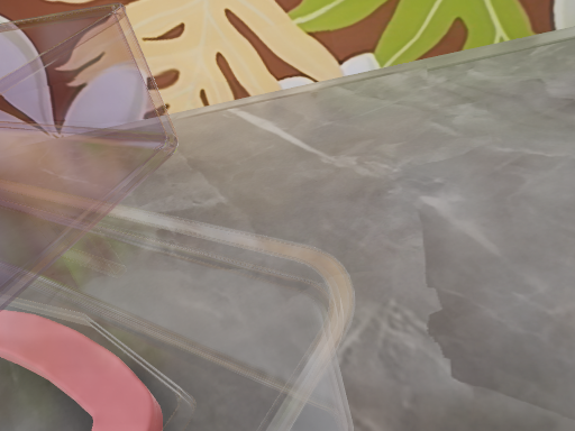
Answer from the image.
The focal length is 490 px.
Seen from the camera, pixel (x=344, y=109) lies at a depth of 10.8 inches.
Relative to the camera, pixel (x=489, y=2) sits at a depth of 11.4 inches.
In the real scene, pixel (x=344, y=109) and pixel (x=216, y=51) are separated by 4.8 inches, point to point.
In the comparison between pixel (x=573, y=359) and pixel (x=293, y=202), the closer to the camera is pixel (x=573, y=359).
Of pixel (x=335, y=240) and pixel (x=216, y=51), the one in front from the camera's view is pixel (x=335, y=240).
